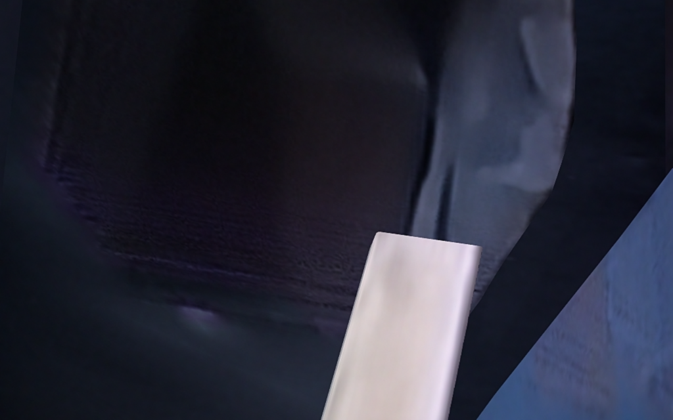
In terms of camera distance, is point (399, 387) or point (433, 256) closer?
point (399, 387)

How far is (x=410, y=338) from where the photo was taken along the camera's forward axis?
22.7cm

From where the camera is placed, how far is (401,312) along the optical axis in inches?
9.09

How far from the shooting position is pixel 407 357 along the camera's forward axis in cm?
22.4

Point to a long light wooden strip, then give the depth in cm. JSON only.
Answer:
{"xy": [374, 363], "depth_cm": 22.3}

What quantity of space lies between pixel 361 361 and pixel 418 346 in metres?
0.014

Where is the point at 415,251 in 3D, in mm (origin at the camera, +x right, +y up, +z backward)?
(20, -10, -241)

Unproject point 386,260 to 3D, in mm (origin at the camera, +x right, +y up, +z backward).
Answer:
(13, -13, -240)

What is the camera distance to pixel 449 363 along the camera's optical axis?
22.2 cm

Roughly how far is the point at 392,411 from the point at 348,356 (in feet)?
0.056

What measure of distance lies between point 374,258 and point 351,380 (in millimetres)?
34

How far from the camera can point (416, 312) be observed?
0.757 feet

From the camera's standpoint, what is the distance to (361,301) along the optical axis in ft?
0.766

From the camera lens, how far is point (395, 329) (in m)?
0.228

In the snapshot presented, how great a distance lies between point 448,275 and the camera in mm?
236

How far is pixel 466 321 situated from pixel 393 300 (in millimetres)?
18
